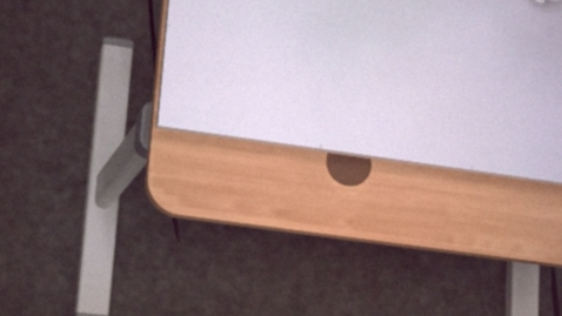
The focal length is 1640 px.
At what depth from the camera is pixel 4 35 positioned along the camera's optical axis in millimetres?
2597

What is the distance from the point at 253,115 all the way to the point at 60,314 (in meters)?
0.677

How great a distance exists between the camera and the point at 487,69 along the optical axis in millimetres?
2090

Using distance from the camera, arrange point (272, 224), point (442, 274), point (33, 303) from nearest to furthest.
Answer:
point (272, 224)
point (33, 303)
point (442, 274)

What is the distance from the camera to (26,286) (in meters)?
2.509

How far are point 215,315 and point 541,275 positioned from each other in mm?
574

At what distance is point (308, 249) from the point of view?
8.701ft

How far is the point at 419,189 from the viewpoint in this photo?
2.042 meters

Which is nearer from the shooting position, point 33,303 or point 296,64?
point 296,64

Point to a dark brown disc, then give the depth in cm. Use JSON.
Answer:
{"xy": [356, 170], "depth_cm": 202.2}

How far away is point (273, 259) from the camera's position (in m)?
2.631

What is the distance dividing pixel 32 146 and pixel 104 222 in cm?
16.9

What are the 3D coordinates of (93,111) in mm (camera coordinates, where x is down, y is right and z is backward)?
(-75, -298, -2608)

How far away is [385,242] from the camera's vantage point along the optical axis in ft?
6.613

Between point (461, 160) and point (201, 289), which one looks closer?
point (461, 160)

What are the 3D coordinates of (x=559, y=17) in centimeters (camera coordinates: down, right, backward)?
(-18.5, 36.5, -214.1)

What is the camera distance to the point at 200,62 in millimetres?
1979

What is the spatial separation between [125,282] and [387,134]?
2.245 ft
